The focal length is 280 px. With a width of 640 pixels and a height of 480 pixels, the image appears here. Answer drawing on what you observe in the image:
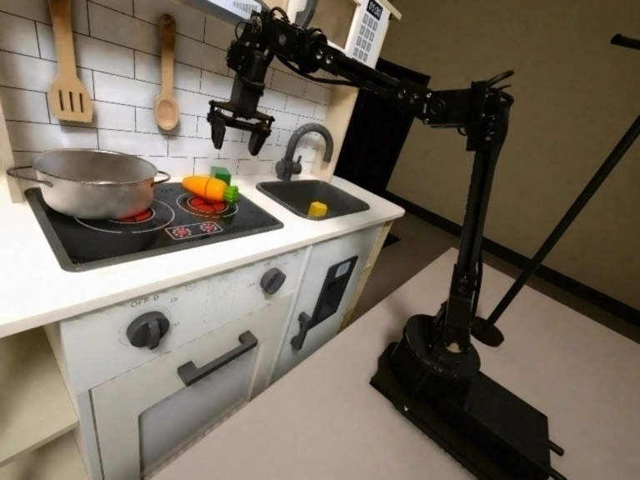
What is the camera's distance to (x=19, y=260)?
0.252 meters

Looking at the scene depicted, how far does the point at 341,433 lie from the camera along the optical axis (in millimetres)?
313

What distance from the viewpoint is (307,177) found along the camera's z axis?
754mm

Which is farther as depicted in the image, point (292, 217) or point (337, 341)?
point (292, 217)

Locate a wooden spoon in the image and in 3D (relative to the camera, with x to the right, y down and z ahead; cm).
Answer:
[165, 116], at (-24.3, -19.4, 43.9)

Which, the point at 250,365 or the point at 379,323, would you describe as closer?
the point at 379,323

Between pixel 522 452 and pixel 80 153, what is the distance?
0.639 metres

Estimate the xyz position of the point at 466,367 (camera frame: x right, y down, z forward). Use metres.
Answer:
(0.181, 0.158, 0.344)

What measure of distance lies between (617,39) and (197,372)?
2.126 ft

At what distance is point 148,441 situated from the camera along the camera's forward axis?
43.3 centimetres

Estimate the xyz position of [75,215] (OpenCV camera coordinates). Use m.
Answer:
(-0.274, -0.028, 0.313)

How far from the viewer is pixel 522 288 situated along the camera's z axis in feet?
2.629

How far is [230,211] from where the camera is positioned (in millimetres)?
445

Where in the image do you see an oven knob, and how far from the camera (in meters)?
[273, 283], 0.425 meters

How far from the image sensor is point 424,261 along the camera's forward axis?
1.848 metres

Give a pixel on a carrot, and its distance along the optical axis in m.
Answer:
[225, 192], 0.441 m

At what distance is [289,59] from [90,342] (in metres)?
0.365

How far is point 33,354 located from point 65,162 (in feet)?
0.825

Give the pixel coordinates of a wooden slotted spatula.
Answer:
[65, 70]

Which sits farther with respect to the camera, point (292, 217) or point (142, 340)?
point (292, 217)

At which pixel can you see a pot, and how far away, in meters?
[124, 178], 0.403 meters

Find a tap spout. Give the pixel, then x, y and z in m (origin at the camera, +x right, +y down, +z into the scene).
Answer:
[317,128], at (-0.005, -0.260, 0.652)

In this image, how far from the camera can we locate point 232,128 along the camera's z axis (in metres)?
0.554
